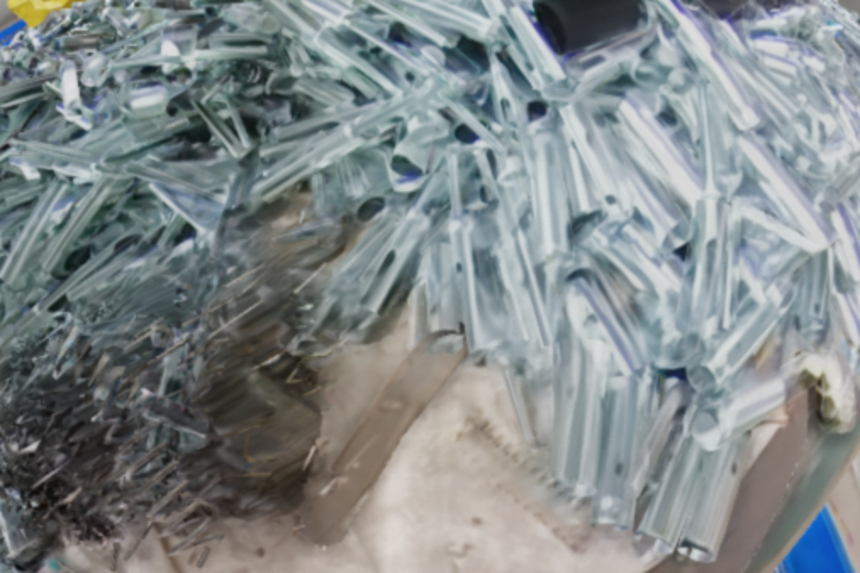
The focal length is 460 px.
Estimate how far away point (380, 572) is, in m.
0.180
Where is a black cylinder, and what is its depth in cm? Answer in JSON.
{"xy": [597, 2], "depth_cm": 16.6}
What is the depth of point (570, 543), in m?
0.183
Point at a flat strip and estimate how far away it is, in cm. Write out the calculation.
Position in the image: (399, 416)
Edges: (363, 417), (400, 442)
Size in pixels = √((400 - 363)² + (442 - 417)²) = 45 px
Physical size ≈ 2.1 cm
Depth = focal length · physical size / size in pixels = 460 · 2.1 / 45 = 21.5 cm
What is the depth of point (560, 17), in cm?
17.4
